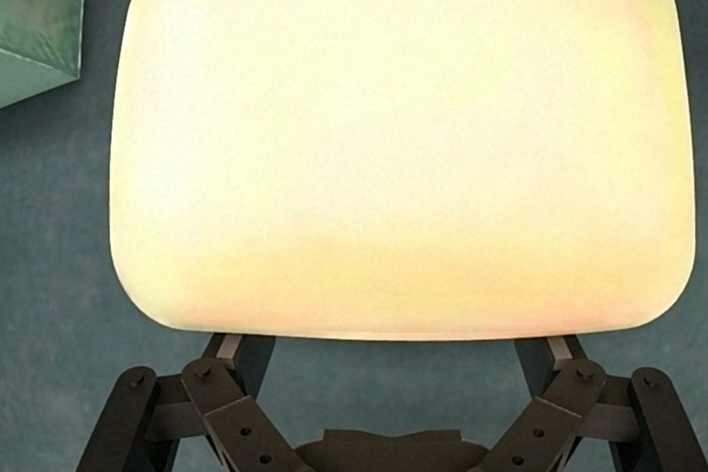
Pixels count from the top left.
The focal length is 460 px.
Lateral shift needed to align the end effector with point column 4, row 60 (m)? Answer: 0.206 metres left
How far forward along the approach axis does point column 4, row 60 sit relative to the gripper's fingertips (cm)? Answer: ~5.4 centimetres
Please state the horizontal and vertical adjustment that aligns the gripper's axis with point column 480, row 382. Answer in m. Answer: 0.046 metres right, 0.083 metres down
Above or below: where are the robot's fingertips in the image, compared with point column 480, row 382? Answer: above
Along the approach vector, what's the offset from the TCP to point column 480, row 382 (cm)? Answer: ~4.7 centimetres
